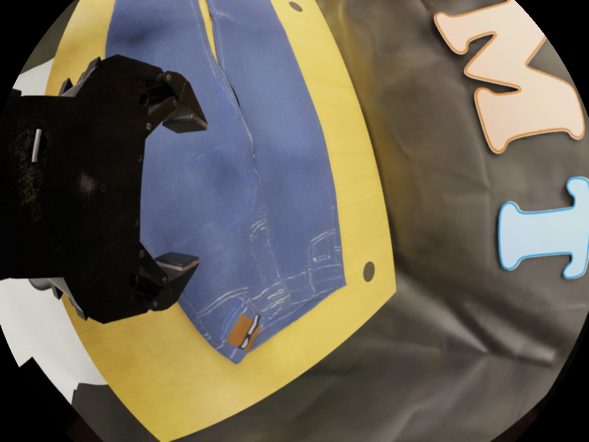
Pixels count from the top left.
(1) Please determine how far apart the spot at pixel (358, 398) and the spot at pixel (228, 106) are. (Unit: millimetres)
Solution: 977 millimetres
(2) Report the depth value at the spot at pixel (313, 14). (Unit: millimetres)
Solution: 523 millimetres
(3) What depth does the camera see the spot at pixel (144, 79) at, in millimetres?
Solution: 72 millimetres
